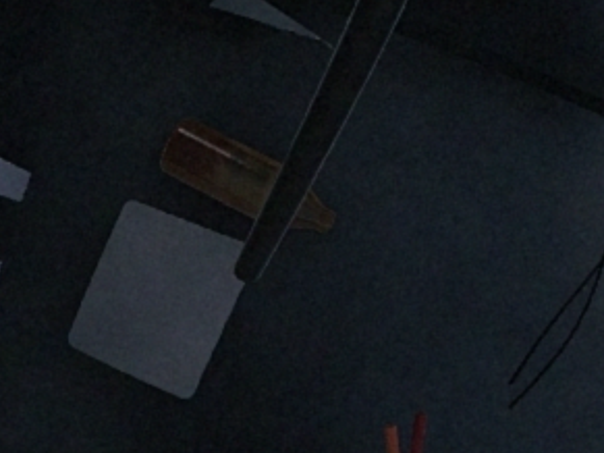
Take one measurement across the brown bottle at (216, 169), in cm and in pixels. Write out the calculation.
Actual size ≈ 6.8 cm
Endpoints: (205, 192), (232, 139)
Apparent size = sqrt((232 - 205)^2 + (192 - 139)^2) = 59 px
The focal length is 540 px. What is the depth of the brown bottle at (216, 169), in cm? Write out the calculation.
Depth = focal length * actual size / apparent size = 540 * 6.8 / 59 = 62.2 cm
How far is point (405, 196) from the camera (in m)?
0.676
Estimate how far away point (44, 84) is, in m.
0.645
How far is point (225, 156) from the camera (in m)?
0.586
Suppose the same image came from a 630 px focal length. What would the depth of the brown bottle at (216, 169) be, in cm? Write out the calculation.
Depth = focal length * actual size / apparent size = 630 * 6.8 / 59 = 72.6 cm
